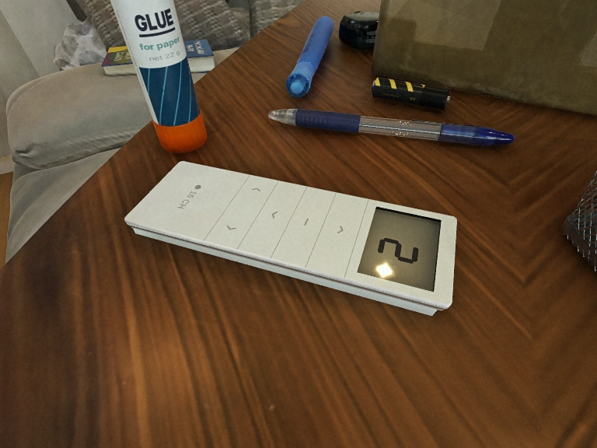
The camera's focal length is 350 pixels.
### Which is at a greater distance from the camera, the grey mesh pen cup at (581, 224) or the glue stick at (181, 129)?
For the grey mesh pen cup at (581, 224) versus the glue stick at (181, 129), the deeper object is the glue stick.

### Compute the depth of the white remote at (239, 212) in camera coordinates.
The photo places the white remote at (239, 212) at a depth of 14.4 centimetres.

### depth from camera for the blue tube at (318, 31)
The camera sees the blue tube at (318, 31) at a depth of 28.2 centimetres.

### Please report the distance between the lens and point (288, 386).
Point (288, 386) appears at a camera distance of 11.2 centimetres.

